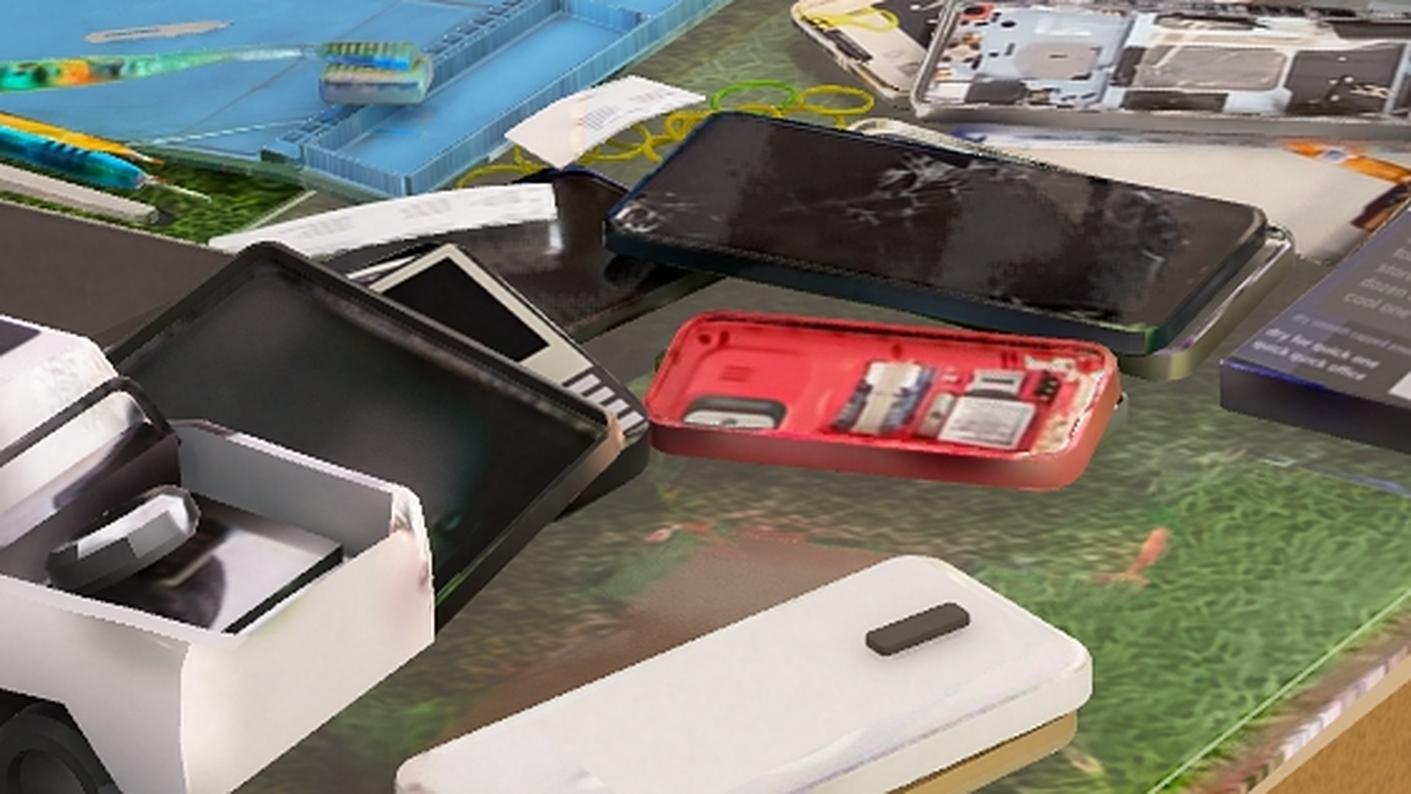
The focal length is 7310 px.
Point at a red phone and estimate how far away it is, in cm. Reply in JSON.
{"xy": [1003, 418], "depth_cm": 181.7}
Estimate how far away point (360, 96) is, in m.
2.01
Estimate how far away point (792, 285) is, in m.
1.89
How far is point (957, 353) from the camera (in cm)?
184.0
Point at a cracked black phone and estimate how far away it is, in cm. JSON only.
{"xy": [879, 224], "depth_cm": 190.1}
